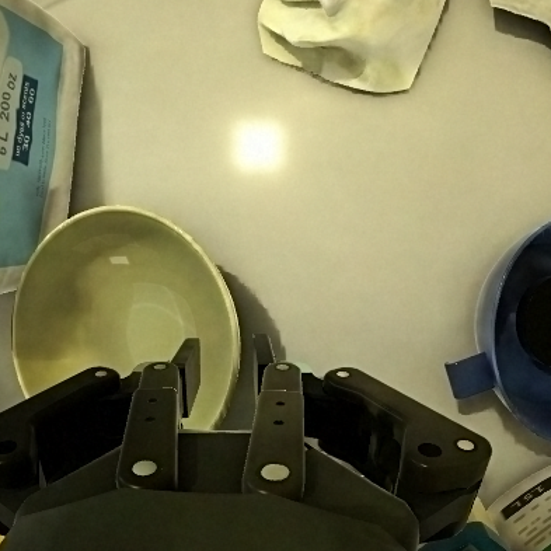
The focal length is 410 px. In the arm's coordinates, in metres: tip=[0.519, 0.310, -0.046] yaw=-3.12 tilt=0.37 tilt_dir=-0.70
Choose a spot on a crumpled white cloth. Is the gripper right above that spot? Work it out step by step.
Crumpled white cloth: pixel (348, 28)
Where the gripper would land: (233, 351)
Error right in the image: about 0.058 m
Error up in the image: about 0.165 m
Image right, in the arm's axes = (cos(yaw), sin(yaw)) = (cos(-3.12), sin(-3.12)) = (-1.000, -0.022)
Image up, in the arm's axes = (-sin(yaw), cos(yaw)) = (0.022, -1.000)
Move = error right * image right + error up * image up = 0.058 * (-1.000, -0.022) + 0.165 * (0.022, -1.000) = (-0.054, -0.166) m
New position = tip + move = (0.519, 0.310) + (-0.054, -0.166) = (0.465, 0.144) m
Distance to move = sqrt((-0.054)^2 + (-0.166)^2) = 0.175 m
Lined up (within 0.02 m)? 0.175 >= 0.02, so no
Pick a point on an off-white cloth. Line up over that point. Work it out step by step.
Off-white cloth: pixel (536, 2)
Where the gripper would land: (233, 351)
Error right in the image: about 0.181 m
Error up in the image: about 0.206 m
Image right, in the arm's axes = (cos(yaw), sin(yaw)) = (cos(-3.12), sin(-3.12)) = (-1.000, -0.022)
Image up, in the arm's axes = (-sin(yaw), cos(yaw)) = (0.022, -1.000)
Move = error right * image right + error up * image up = 0.181 * (-1.000, -0.022) + 0.206 * (0.022, -1.000) = (-0.176, -0.210) m
New position = tip + move = (0.519, 0.310) + (-0.176, -0.210) = (0.343, 0.100) m
Distance to move = sqrt((-0.176)^2 + (-0.210)^2) = 0.274 m
Lined up before the move (within 0.02 m)? 0.274 >= 0.02, so no
